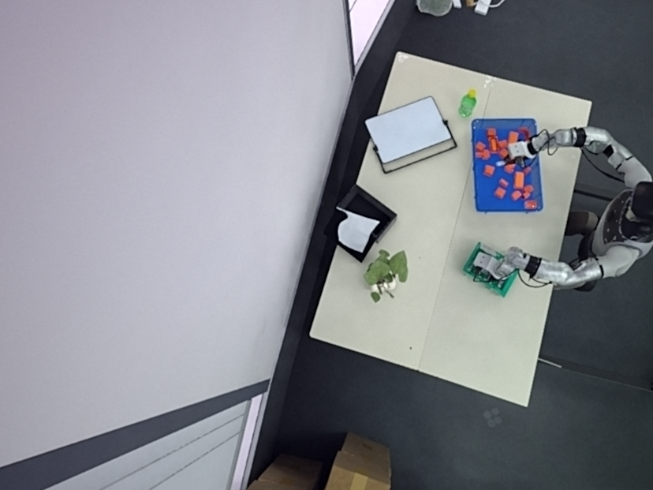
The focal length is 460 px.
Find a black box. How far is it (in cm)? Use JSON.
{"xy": [356, 205], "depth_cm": 178.0}
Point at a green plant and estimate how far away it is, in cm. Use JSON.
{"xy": [383, 271], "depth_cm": 145.5}
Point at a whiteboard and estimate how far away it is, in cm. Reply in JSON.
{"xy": [389, 138], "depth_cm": 183.5}
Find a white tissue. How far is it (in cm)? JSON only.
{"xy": [348, 230], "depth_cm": 168.5}
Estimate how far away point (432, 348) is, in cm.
166.6
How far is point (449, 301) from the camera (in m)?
1.700
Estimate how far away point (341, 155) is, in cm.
240.5
